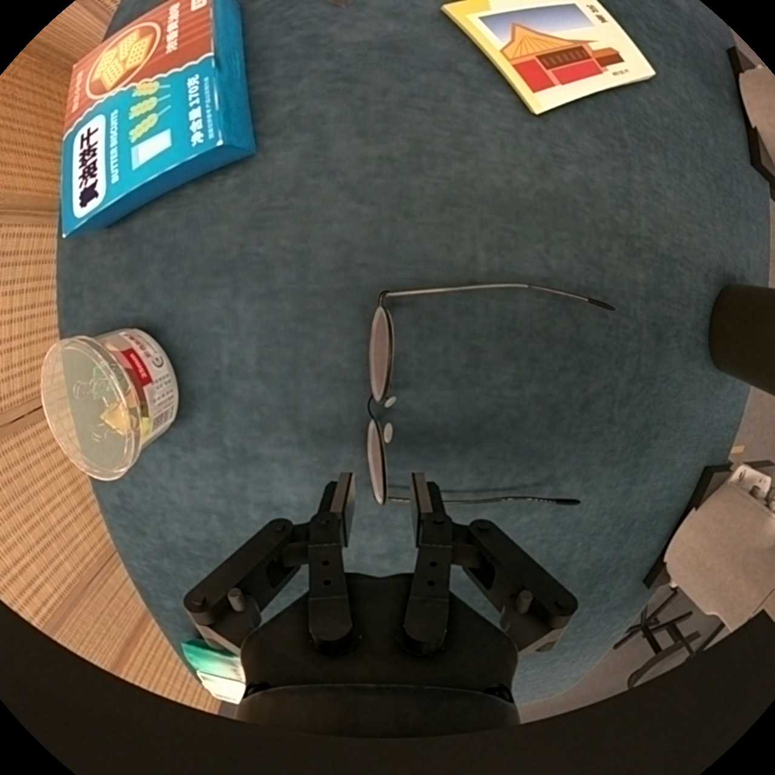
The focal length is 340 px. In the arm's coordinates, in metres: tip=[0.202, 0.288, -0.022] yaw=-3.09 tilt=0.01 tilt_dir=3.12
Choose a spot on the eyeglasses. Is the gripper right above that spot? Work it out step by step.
Eyeglasses: pixel (379, 367)
Where the gripper would land: (382, 480)
Offset right in the image ~ -0.001 m
Offset up in the image ~ 0.062 m
Image right, in the arm's axes = (cos(yaw), sin(yaw)) = (cos(-3.09), sin(-3.09)) = (-0.999, -0.052)
Image up, in the arm's axes = (-sin(yaw), cos(yaw)) = (0.052, -0.999)
Move = offset right * image right + offset up * image up = -0.001 * (-0.999, -0.052) + 0.062 * (0.052, -0.999) = (0.004, -0.062) m
Target = tip + move = (0.202, 0.288) + (0.004, -0.062) = (0.206, 0.226) m
Distance to move = sqrt(0.004**2 + (-0.062)**2) = 0.062 m
Lined up (within 0.02 m)? 0.062 >= 0.02, so no
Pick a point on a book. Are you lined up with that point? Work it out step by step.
Book: pixel (579, 61)
Where the gripper would land: (382, 480)
Offset right in the image ~ 0.141 m
Offset up in the image ~ 0.287 m
Image right, in the arm's axes = (cos(yaw), sin(yaw)) = (cos(-3.09), sin(-3.09)) = (-0.999, -0.052)
Image up, in the arm's axes = (-sin(yaw), cos(yaw)) = (0.052, -0.999)
Move = offset right * image right + offset up * image up = 0.141 * (-0.999, -0.052) + 0.287 * (0.052, -0.999) = (-0.126, -0.294) m
Target = tip + move = (0.202, 0.288) + (-0.126, -0.294) = (0.076, -0.006) m
Distance to move = sqrt((-0.126)**2 + (-0.294)**2) = 0.320 m
Lined up (within 0.02 m)? 0.320 >= 0.02, so no
